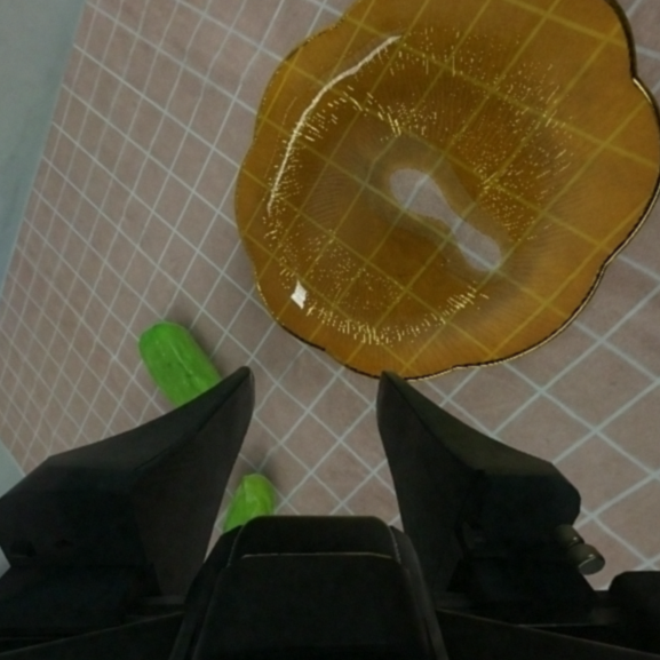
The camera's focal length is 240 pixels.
<question>Under 33 cm from the camera, the amber plate at (374, 97)?</question>
<answer>yep</answer>
<question>Under 10 cm from the camera, the green vegetable at (177, 366)?</question>
<answer>nope</answer>
<question>Under 60 cm from the camera, the spot at (47, 7)?</question>
<answer>yep</answer>
<question>Under 50 cm from the camera, the spot at (158, 217)?</question>
<answer>yep</answer>
